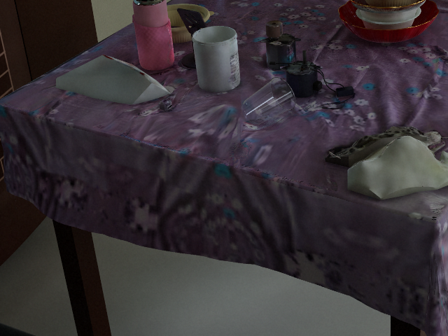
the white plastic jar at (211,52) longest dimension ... 0.13 metres.
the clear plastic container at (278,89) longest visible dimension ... 0.10 metres.
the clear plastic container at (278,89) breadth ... 0.06 metres.
